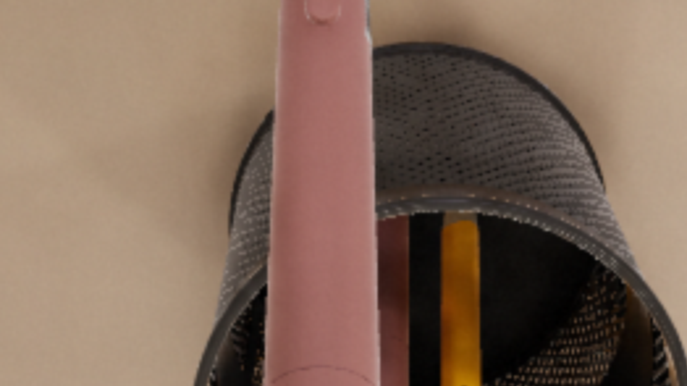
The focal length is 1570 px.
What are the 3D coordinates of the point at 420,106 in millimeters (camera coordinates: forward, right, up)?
(291, 14, 16)

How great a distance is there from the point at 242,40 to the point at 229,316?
0.101m

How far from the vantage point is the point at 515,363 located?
0.353m

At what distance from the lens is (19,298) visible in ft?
1.154

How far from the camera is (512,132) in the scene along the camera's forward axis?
0.285 metres

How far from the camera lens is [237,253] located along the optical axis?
0.916 feet

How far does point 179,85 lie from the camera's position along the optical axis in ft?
1.101

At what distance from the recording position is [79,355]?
0.357 meters

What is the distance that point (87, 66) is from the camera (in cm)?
33.4

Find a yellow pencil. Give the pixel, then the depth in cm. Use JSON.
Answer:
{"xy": [462, 290], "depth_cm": 30.5}

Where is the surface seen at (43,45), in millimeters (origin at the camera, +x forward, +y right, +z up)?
(333, -63, 31)

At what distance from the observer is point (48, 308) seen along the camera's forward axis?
35.3cm
